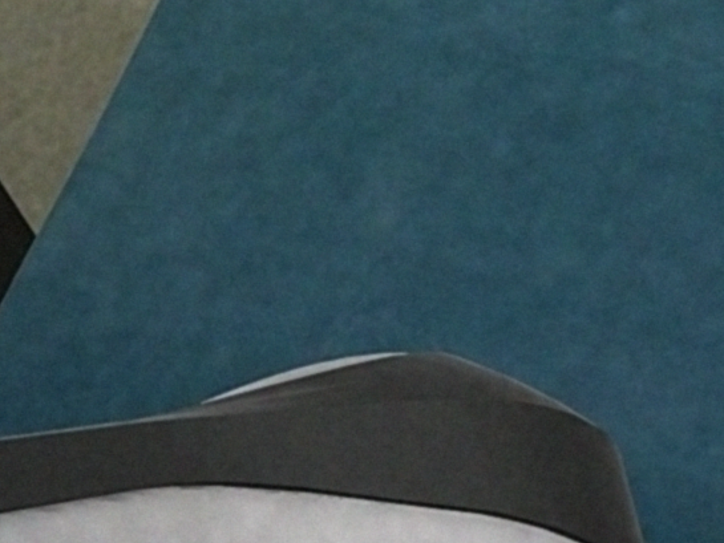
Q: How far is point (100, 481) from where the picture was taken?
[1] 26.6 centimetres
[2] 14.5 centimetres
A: 1
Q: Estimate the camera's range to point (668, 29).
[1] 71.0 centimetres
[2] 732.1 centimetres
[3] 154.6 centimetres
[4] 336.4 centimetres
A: 1
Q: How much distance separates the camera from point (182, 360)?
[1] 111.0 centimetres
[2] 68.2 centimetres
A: 2
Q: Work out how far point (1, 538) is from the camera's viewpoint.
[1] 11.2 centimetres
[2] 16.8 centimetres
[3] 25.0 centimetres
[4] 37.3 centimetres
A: 3
